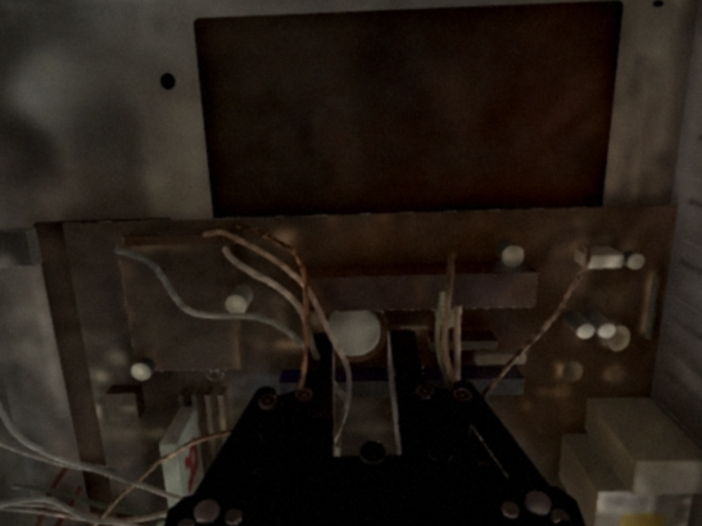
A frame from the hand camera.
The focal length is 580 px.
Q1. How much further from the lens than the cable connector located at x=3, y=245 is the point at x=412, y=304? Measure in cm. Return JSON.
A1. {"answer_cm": 4.4}

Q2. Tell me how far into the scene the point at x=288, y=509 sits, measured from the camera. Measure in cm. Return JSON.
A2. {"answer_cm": 12.4}

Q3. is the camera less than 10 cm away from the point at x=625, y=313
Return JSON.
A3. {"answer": false}

